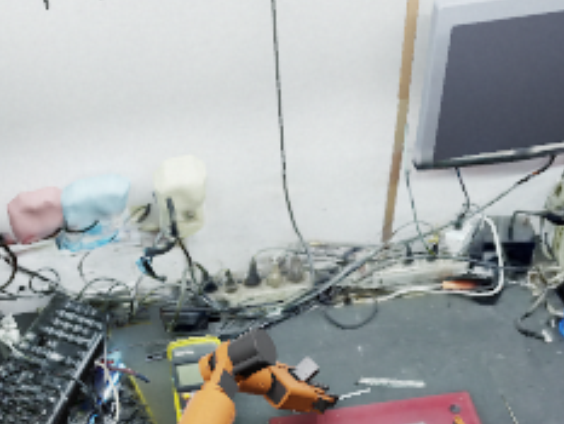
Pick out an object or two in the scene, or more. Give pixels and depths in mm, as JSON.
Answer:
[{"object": "beige power strip", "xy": [301, 282], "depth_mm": 1546}]

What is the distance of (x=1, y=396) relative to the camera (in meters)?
1.29

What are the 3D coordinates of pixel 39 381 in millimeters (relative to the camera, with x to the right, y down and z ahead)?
(-410, 287, 1306)

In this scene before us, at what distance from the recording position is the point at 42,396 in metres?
1.29

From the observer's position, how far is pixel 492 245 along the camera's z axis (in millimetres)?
1529

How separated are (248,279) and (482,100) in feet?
1.74

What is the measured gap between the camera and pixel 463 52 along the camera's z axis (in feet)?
4.10

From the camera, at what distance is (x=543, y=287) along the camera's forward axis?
154.6cm

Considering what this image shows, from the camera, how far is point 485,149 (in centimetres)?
138.8

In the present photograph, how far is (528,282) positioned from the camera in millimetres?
1561

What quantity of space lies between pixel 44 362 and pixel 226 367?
447mm

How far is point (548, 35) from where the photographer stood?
49.70 inches

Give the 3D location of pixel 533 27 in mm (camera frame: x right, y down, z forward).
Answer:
(367, -269, 1248)
